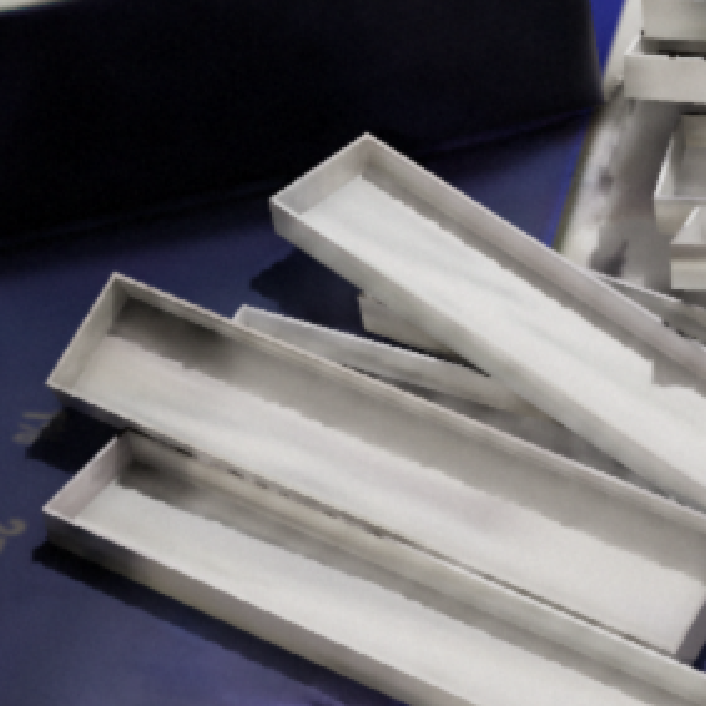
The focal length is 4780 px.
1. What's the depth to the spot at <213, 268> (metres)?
2.00 metres.
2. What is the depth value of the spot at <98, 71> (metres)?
1.99 metres.
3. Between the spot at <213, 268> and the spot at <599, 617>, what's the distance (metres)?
0.29 metres.
